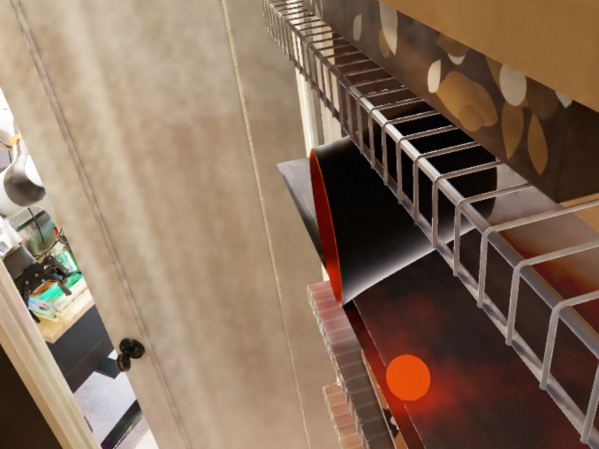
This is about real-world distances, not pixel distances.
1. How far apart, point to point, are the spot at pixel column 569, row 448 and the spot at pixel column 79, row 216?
1049 mm
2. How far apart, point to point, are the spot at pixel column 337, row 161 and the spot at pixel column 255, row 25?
443 mm
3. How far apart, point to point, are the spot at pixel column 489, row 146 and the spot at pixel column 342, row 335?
658 mm
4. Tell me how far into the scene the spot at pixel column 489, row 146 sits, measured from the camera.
293 mm
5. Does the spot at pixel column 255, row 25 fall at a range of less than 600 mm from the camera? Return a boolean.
false
